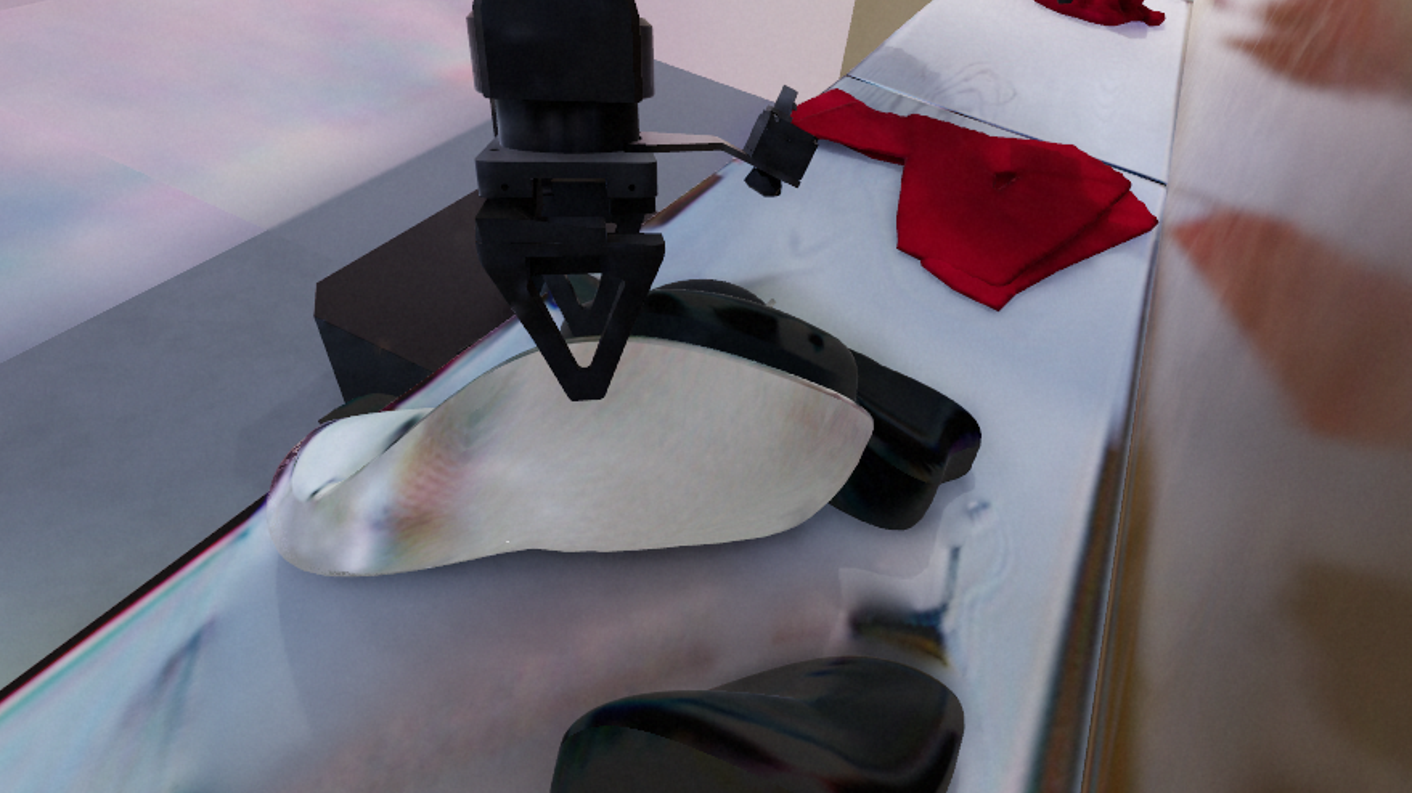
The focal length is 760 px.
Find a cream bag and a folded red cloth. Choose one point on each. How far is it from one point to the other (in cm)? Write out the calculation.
Cream bag: at (665, 471), depth ≈ 36.9 cm
Folded red cloth: at (937, 185), depth ≈ 74.6 cm
Difference across the image ≈ 31.1 cm
Depth difference = 74.6 − 36.9 = 37.7 cm
Straight-line distance = √(difference across the image² + depth difference²) = √(31.1² + 37.7²) = 48.9 cm
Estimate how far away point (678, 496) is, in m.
0.378
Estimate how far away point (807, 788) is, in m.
0.268
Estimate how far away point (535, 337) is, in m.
0.303
